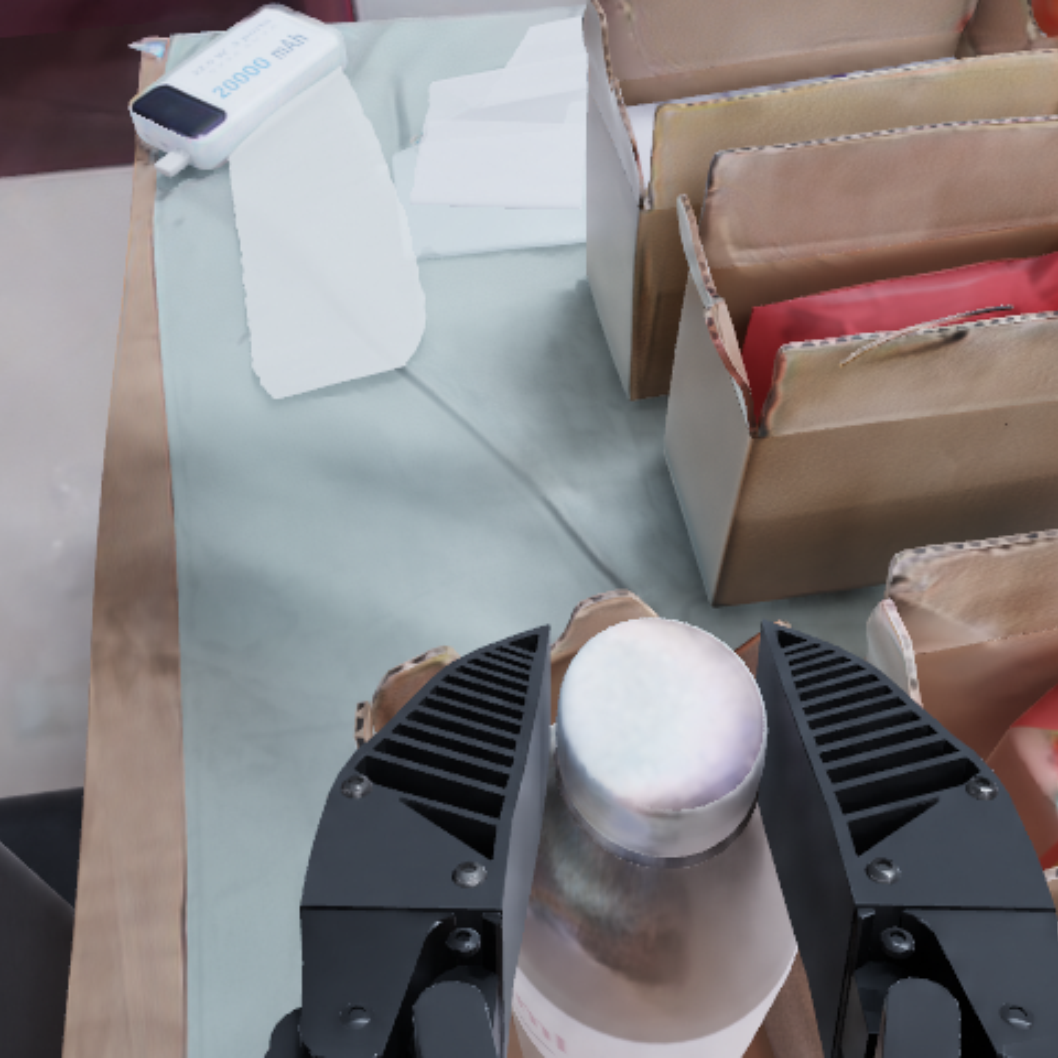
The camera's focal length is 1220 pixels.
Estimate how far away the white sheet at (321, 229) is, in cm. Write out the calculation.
Real size: about 10.4 cm
Endpoints: (240, 248), (405, 210)
Apparent size = sqrt((405 - 240)^2 + (248 - 210)^2) = 169 px
Depth = focal length * real size / apparent size = 1220 * 10.4 / 169 = 75.1 cm
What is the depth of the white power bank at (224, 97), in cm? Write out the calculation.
Real size: about 15.0 cm
Endpoints: (154, 147), (328, 24)
Apparent size = sqrt((328 - 154)^2 + (147 - 24)^2) = 213 px
Depth = focal length * real size / apparent size = 1220 * 15.0 / 213 = 85.9 cm
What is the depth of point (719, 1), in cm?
61.7
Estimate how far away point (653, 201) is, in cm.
57.6
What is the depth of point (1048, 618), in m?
0.45
